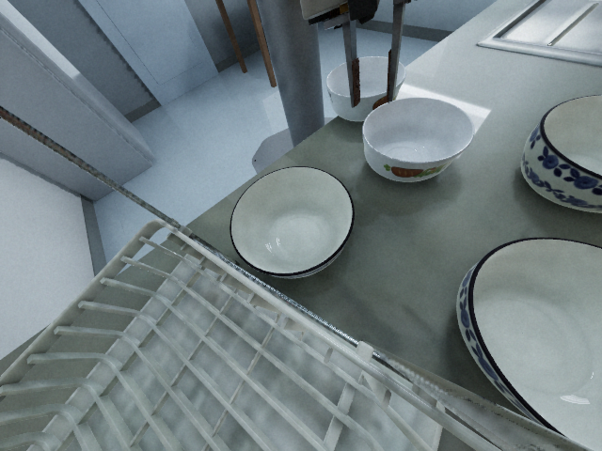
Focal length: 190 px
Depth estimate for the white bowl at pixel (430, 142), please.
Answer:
320mm
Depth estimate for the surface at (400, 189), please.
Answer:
302mm
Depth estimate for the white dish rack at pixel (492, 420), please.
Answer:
24mm
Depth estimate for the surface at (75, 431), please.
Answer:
177mm
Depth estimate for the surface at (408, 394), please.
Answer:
81mm
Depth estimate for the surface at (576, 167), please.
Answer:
197mm
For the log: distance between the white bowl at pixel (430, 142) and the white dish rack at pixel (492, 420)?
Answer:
388mm
